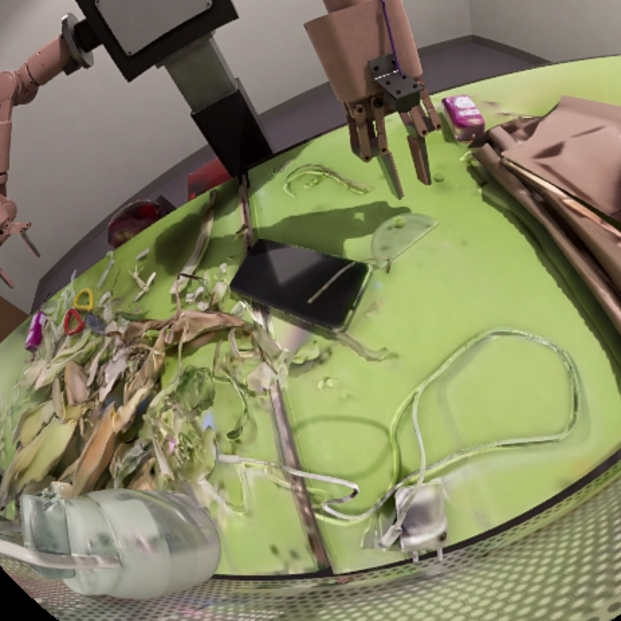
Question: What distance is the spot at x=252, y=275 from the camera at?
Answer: 37.0 centimetres

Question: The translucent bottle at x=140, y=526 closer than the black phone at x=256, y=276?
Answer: Yep

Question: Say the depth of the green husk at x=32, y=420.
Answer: 36.1 centimetres

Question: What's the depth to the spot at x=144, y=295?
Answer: 46.6 centimetres

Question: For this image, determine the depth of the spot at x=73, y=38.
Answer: 33.6 centimetres

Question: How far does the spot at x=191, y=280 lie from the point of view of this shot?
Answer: 43.5 centimetres

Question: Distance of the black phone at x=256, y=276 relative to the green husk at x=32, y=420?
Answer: 47.7 centimetres

